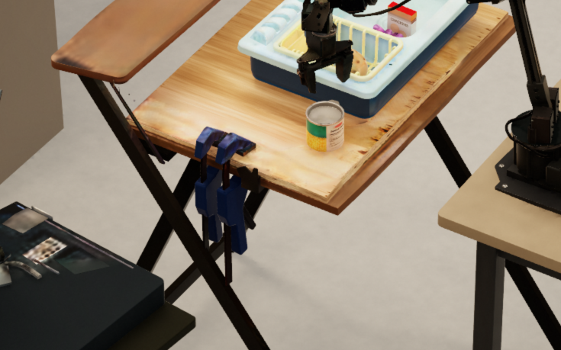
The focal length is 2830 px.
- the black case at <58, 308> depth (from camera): 430 cm
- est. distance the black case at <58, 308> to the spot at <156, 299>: 15 cm
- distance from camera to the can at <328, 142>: 450 cm
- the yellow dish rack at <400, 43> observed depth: 458 cm
